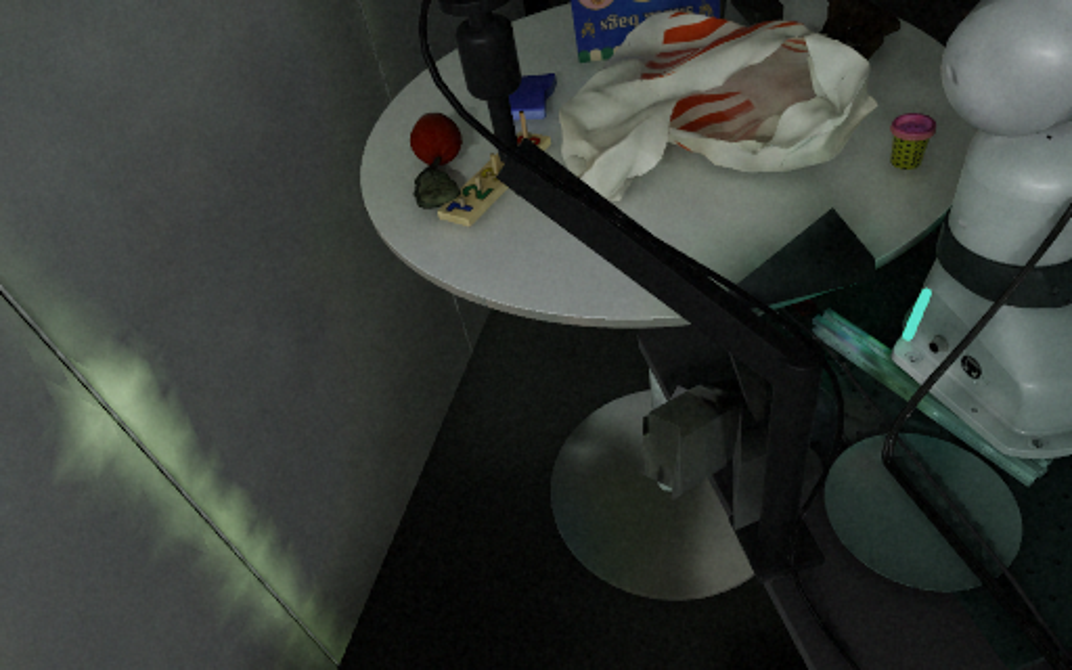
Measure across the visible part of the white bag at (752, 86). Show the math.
True size: about 40.1 cm
Endpoints: (559, 120), (868, 66)
Size in the image = sqrt((868 - 559)^2 + (120 - 66)^2) = 314 px
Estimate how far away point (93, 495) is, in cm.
104.1
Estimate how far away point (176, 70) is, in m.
1.12
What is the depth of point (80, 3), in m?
0.96
